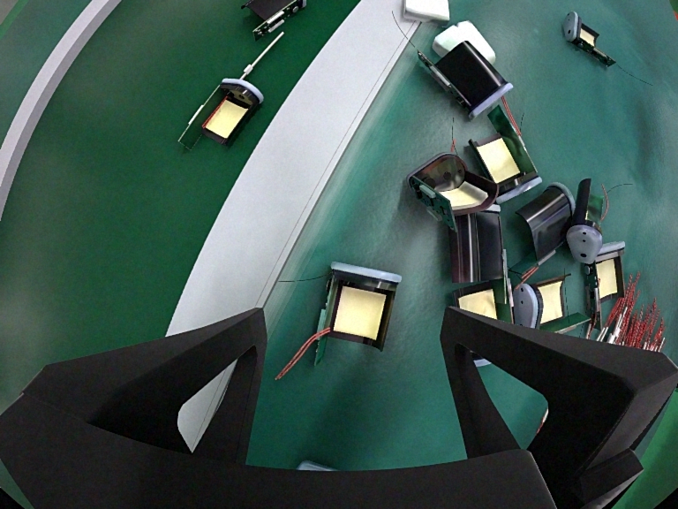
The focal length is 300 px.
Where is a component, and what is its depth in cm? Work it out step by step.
Pixel: (363, 312)
Edge pixels: (319, 318), (382, 349)
Apparent size = sqrt((382 - 319)^2 + (349 - 318)^2) = 70 px
Physical size: about 3.6 cm
Depth = focal length * physical size / apparent size = 300 * 3.6 / 70 = 15.4 cm
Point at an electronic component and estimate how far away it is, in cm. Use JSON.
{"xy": [546, 306], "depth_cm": 15.6}
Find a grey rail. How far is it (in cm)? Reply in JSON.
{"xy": [221, 277], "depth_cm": 16.5}
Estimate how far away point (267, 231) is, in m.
0.17
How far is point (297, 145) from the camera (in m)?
0.17
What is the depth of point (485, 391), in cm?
7.9
